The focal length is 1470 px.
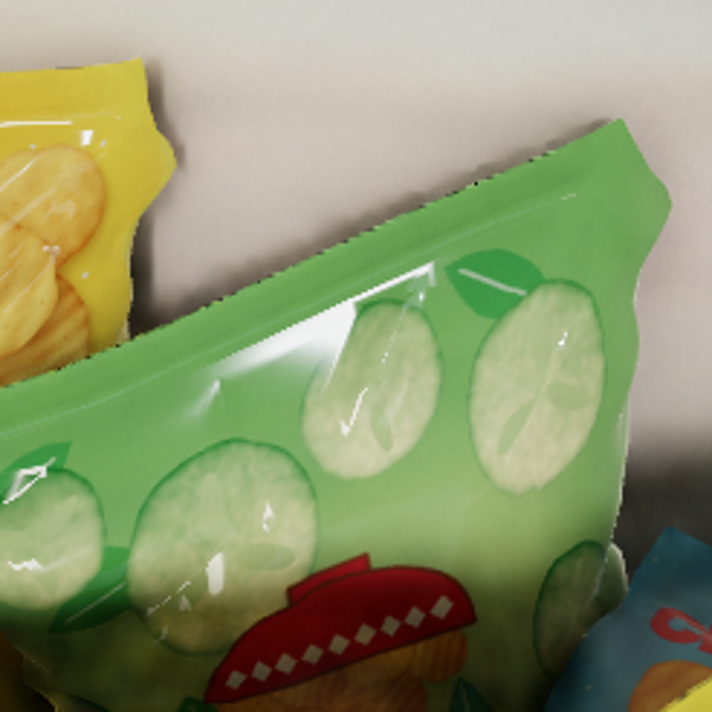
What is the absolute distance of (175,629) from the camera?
26.7cm

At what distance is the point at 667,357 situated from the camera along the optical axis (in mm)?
323

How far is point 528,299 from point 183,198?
0.261 feet

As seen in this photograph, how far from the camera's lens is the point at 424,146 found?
29.9 cm

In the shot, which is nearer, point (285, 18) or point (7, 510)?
point (7, 510)

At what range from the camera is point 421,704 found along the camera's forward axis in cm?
28.3

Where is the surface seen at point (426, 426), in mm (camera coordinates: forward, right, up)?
(273, 13, -13)

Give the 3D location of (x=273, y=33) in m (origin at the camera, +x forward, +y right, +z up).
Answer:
(0.288, -0.016, 0.064)

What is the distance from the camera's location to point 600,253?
28.4 centimetres

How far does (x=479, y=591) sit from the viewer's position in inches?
11.03

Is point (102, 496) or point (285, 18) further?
point (285, 18)

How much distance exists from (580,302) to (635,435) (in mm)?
62

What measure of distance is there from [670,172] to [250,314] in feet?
0.300

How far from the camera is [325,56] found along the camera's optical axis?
289mm

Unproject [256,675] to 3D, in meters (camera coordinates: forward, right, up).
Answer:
(0.273, -0.018, -0.059)

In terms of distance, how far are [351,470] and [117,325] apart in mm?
56

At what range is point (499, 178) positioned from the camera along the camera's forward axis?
27.1cm

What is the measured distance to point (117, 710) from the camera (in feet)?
0.883

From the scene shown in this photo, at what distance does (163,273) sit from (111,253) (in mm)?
39

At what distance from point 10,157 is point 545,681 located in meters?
0.144
